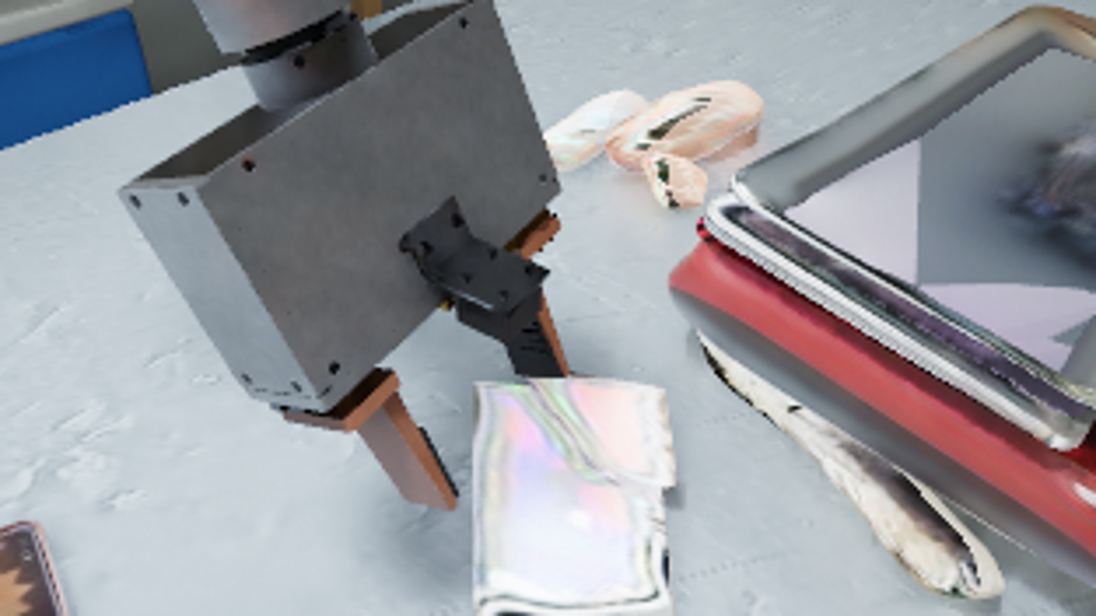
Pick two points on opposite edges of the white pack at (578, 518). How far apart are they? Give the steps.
Physical span: about 9.5 cm
Edges: (472, 518), (665, 518)
Span in the image = 665 - 472 = 193 px
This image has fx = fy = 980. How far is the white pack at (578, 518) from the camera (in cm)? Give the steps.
Depth = focal length * physical span / span in the image = 980 * 9.5 / 193 = 48.2 cm
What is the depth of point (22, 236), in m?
0.645
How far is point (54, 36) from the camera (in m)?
1.675
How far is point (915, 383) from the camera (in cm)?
45.9
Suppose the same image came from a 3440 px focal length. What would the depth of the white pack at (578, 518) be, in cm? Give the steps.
Depth = focal length * physical span / span in the image = 3440 * 9.5 / 193 = 169.3 cm
